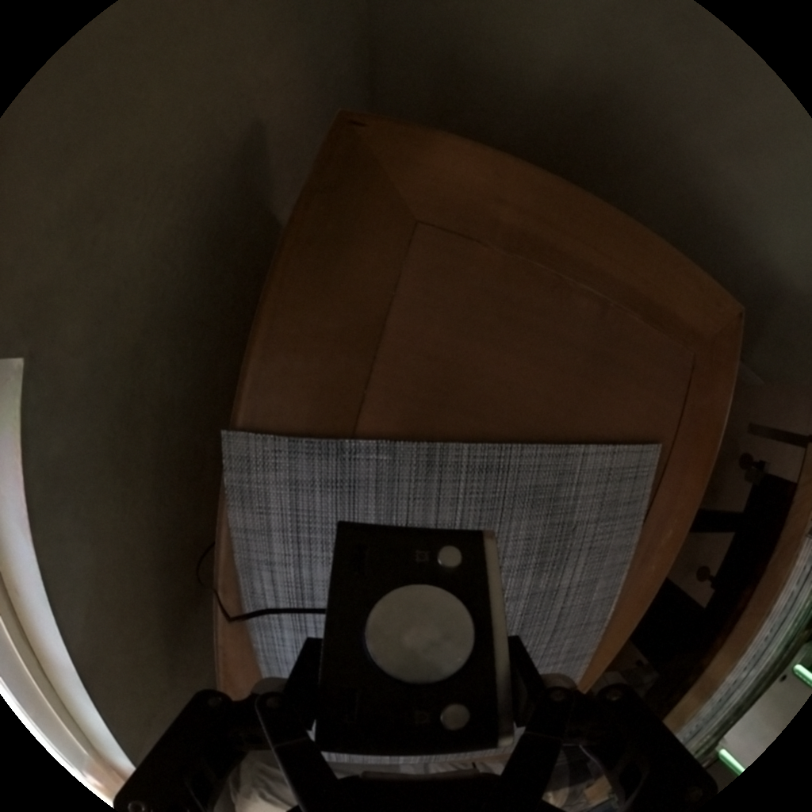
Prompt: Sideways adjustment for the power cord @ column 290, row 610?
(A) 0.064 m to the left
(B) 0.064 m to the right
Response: (A)

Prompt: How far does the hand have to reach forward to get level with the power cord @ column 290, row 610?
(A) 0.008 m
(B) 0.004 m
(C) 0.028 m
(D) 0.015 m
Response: (C)

